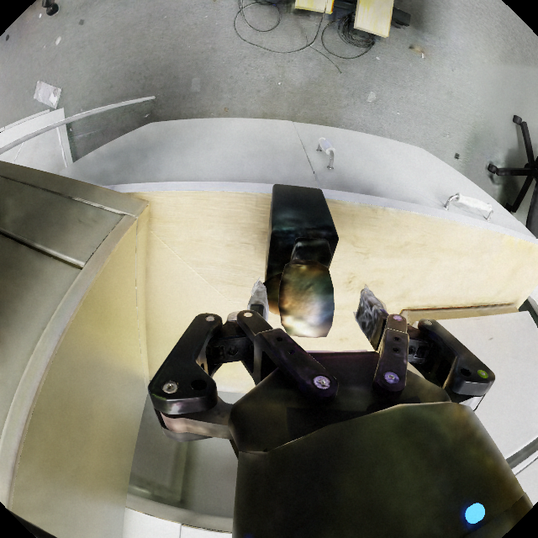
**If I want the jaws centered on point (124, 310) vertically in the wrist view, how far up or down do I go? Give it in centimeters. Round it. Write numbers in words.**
Down: seven centimetres

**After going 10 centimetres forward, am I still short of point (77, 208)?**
No

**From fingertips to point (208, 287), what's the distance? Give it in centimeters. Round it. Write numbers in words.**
Twenty-three centimetres

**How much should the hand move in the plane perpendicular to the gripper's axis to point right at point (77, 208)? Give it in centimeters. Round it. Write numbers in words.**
Left: twenty-five centimetres and up: seven centimetres

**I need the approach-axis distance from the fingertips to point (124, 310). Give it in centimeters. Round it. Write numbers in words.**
Nine centimetres

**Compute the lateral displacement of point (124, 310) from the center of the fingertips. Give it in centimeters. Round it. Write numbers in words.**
Left: twenty-two centimetres

